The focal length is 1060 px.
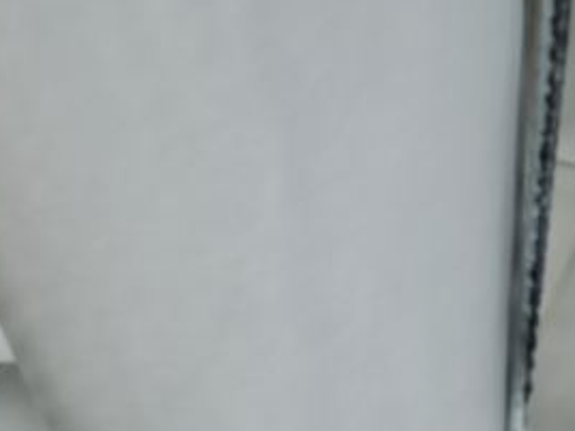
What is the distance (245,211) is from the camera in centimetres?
16.9

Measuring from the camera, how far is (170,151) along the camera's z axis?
160mm

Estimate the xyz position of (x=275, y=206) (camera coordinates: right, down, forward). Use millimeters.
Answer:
(-2, -1, 170)

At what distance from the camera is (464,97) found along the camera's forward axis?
0.578ft

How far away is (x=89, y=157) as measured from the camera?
162 mm

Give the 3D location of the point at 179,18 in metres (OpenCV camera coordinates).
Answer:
(-0.014, -0.027, 0.146)

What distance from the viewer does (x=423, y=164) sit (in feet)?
0.58

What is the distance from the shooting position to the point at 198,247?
0.568ft

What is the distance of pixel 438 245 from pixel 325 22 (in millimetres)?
56

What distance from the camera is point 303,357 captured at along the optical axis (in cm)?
19.3

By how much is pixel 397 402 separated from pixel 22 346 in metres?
0.07

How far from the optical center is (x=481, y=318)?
0.22 metres

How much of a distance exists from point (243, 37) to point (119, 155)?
0.03 metres

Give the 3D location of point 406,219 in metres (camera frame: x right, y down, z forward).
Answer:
(0.021, 0.001, 0.183)

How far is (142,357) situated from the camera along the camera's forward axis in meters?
0.19

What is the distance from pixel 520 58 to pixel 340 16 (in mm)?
51
